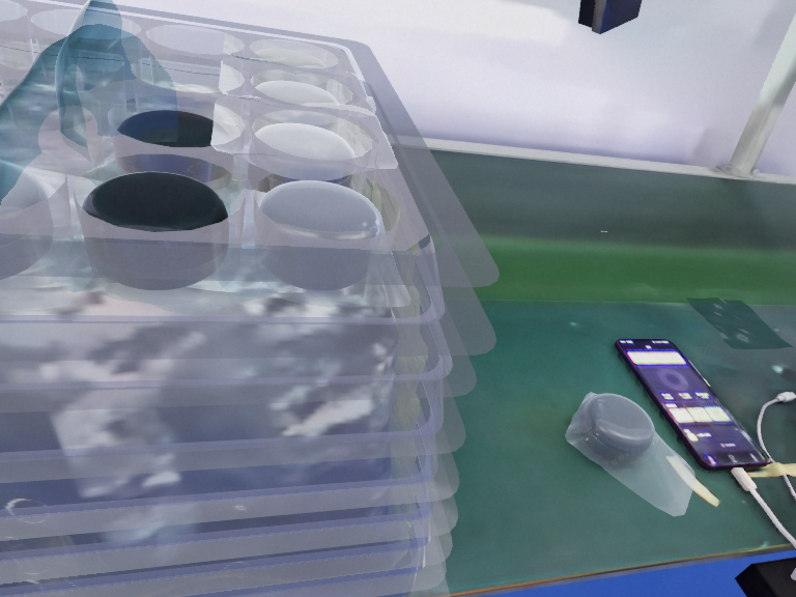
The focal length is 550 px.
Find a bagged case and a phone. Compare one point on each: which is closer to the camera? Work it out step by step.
Bagged case: at (627, 425), depth ≈ 44.1 cm
Phone: at (690, 394), depth ≈ 52.4 cm
Compare the depths: 44.1 < 52.4
Closer to the camera: bagged case
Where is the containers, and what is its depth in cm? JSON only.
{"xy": [321, 140], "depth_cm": 30.0}
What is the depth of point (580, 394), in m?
0.51
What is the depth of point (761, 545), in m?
0.41
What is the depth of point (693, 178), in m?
1.03
